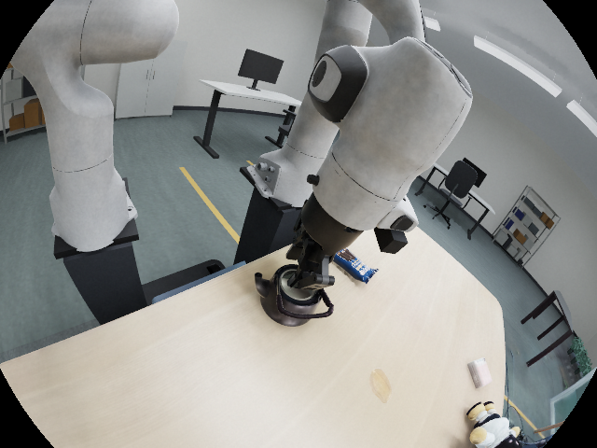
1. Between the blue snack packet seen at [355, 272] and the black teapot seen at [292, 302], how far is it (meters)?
0.194 m.
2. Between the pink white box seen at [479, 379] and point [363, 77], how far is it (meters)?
0.597 m.
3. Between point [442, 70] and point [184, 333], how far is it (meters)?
0.387 m.
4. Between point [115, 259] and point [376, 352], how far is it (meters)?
0.489 m.
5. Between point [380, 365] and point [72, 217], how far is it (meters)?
0.551 m.
